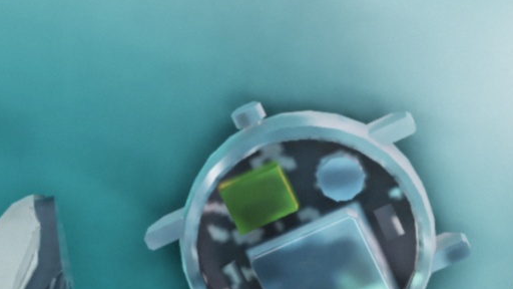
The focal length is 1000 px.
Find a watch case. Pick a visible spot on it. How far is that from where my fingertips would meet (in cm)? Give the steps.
Where the fingertips would meet: at (294, 207), depth ≈ 13.1 cm
Watch case: at (318, 285), depth ≈ 14.4 cm
Ahead = object depth - fingertip depth = 14.4 - 13.1 = 1.3 cm
Right of the fingertips ≈ 0.3 cm
Down from the fingertips ≈ 1.2 cm
Straight-line distance = √(ahead² + right² + down²) = √(1.3² + 0.3² + 1.2²) = 1.8 cm
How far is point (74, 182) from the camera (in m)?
0.153
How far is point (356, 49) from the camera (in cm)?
14.8
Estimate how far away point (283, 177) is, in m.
0.144
